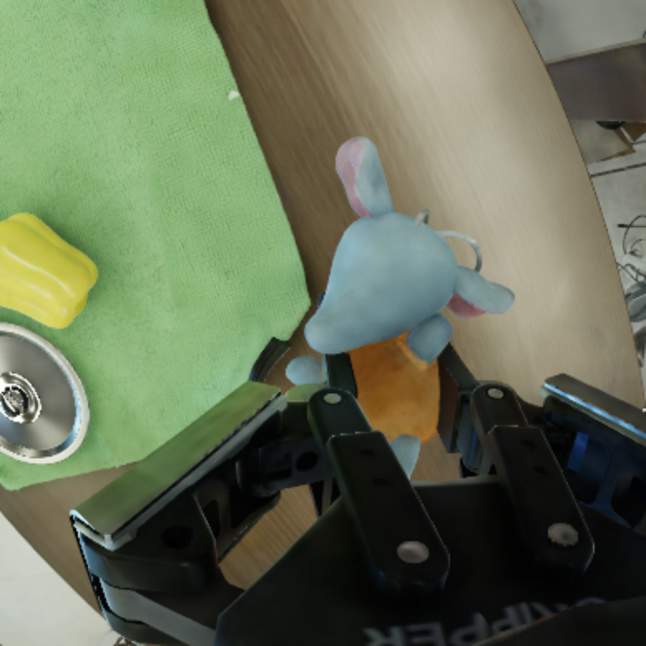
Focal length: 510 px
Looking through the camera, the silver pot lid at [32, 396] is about 10.5 inches away.
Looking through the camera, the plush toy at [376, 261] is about 5.5 inches away.
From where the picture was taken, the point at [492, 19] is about 8.4 inches away.
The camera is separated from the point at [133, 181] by 9.1 inches.
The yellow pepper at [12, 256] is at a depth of 7.9 inches.
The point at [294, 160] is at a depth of 9.3 inches.
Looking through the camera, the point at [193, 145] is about 8.9 inches away.
